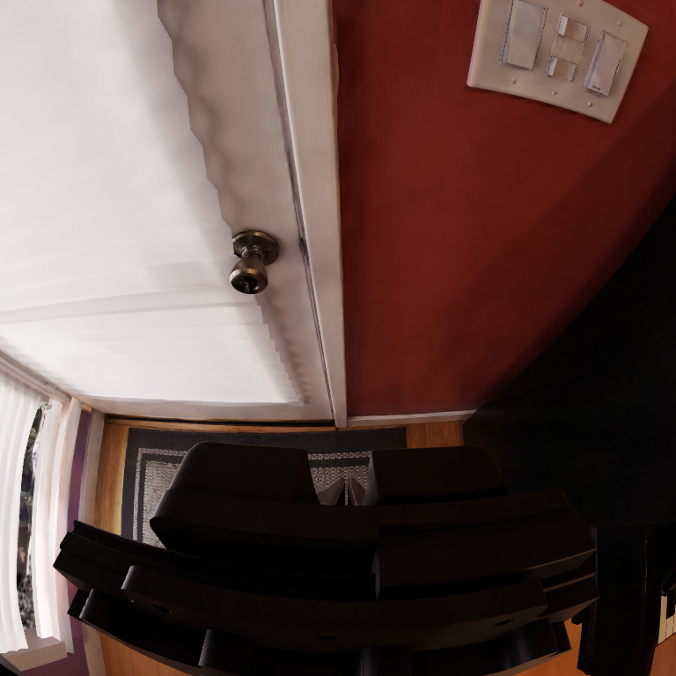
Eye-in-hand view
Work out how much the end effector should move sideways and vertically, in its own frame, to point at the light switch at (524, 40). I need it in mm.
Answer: 139 to the right / 274 up
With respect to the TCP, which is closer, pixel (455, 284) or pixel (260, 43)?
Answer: pixel (260, 43)
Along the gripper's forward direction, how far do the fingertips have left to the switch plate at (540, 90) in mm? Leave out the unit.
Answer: 179
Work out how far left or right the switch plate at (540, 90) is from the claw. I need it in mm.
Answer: 170 to the right
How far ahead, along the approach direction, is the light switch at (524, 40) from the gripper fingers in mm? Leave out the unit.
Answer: 151
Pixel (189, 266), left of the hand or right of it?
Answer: left
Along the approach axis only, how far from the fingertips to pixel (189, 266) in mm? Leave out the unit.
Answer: 302
